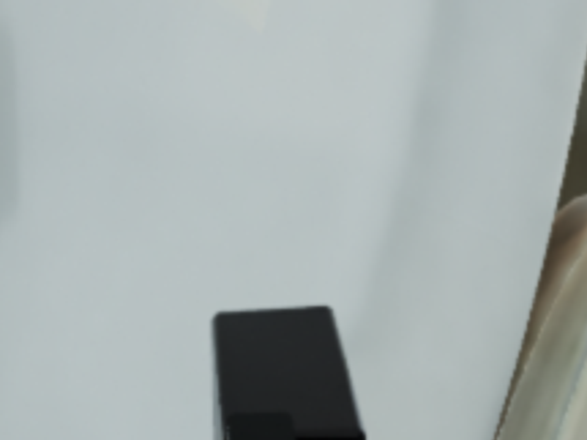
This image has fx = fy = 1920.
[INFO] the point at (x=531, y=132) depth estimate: 28.9 centimeters.
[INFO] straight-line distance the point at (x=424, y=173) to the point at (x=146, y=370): 8.8 centimeters.
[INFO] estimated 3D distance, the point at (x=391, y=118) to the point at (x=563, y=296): 6.1 centimeters.
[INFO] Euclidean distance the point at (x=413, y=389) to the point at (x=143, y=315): 8.5 centimeters.
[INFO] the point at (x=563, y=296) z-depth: 31.2 centimeters.
